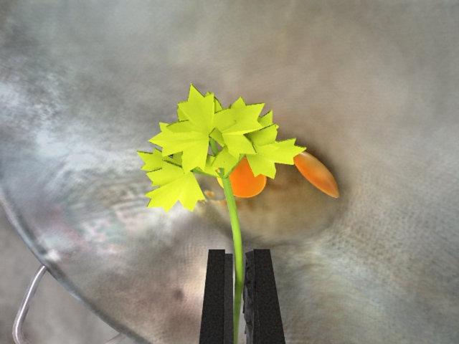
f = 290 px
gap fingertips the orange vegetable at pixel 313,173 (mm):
63
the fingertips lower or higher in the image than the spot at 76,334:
higher
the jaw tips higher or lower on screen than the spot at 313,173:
lower
